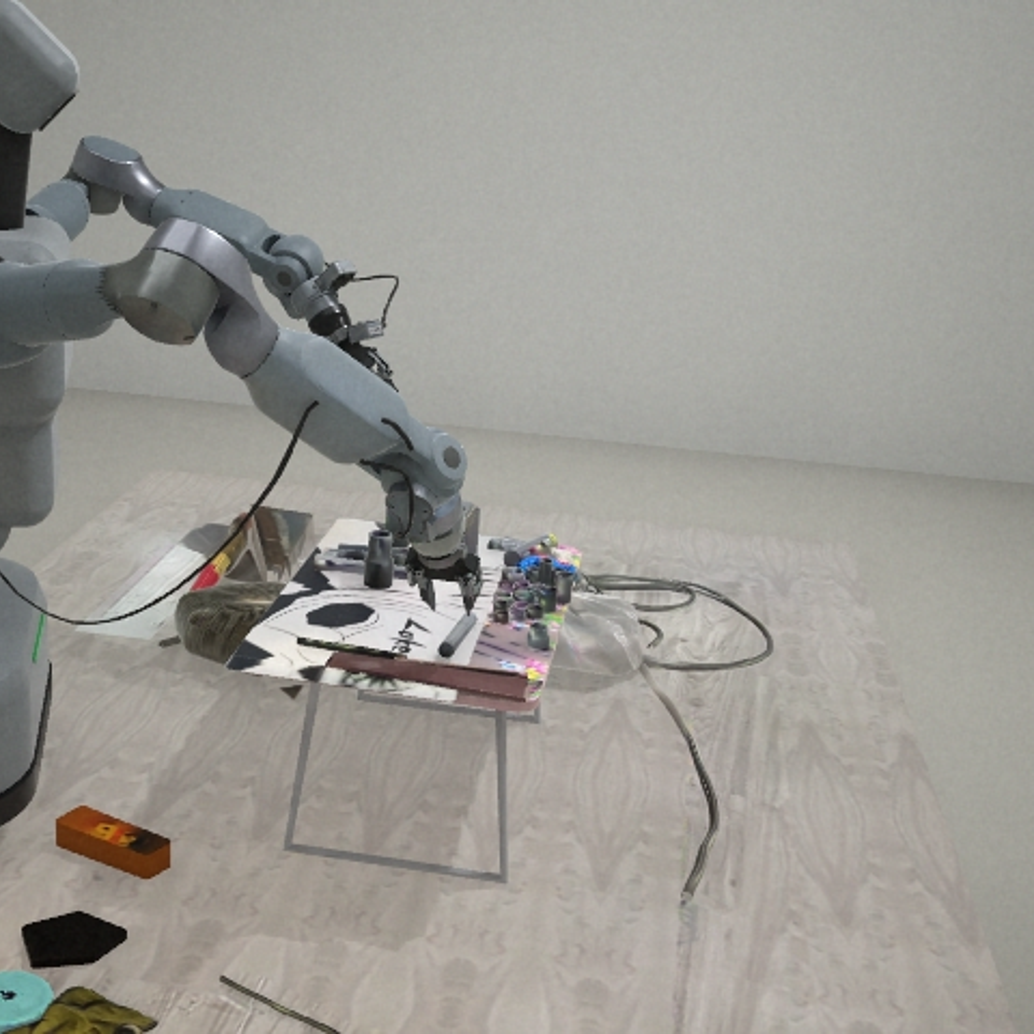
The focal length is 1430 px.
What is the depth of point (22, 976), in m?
1.65
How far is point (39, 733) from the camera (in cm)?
204.0
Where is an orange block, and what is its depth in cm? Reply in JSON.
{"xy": [134, 858], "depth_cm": 188.8}
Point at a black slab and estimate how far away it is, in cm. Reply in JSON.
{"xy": [91, 944], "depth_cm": 173.5}
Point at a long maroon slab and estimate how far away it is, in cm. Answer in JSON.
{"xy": [511, 690], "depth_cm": 177.4}
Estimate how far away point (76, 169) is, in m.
2.34
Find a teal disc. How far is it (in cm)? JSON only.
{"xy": [7, 991], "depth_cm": 162.3}
